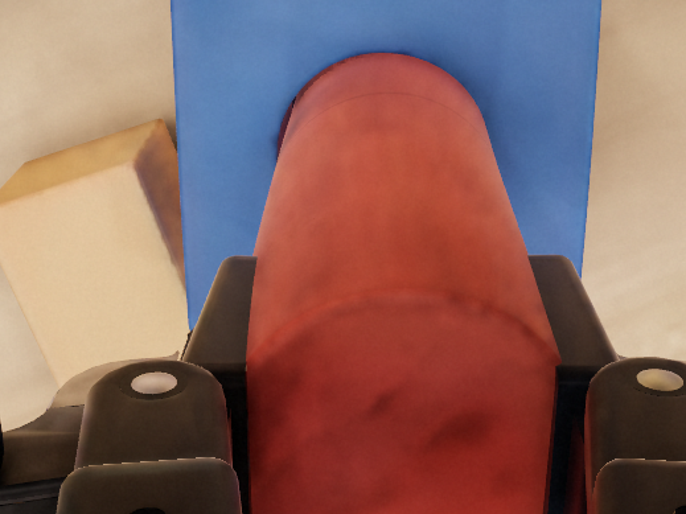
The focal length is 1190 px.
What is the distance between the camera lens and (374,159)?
0.149 meters

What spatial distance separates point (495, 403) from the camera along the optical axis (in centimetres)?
11.5

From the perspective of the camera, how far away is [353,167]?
14.8 centimetres

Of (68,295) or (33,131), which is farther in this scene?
(33,131)

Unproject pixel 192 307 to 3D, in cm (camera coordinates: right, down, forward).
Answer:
(-2.9, 1.0, 22.9)

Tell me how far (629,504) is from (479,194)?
0.073 m

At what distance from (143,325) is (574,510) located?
173 millimetres

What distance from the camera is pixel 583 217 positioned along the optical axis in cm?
21.9

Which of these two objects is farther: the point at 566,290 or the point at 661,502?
the point at 566,290

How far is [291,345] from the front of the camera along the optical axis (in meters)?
0.113

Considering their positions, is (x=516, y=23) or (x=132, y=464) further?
(x=516, y=23)

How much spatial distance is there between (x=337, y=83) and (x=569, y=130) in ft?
0.148

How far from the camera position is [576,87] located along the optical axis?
0.690 ft

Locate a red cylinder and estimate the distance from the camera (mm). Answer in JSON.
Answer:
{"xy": [423, 492], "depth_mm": 119}

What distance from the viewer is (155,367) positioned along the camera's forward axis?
108 mm

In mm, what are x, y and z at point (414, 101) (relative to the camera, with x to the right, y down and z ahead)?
(11, -23, 179)

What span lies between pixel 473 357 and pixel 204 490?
41 mm

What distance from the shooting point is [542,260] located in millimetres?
142
